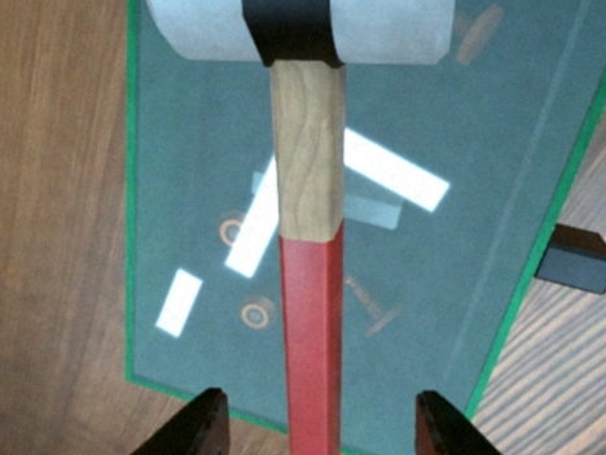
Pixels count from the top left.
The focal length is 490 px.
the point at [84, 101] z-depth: 28.9 cm
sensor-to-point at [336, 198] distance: 14.1 cm
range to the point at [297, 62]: 12.1 cm
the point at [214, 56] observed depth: 12.8 cm
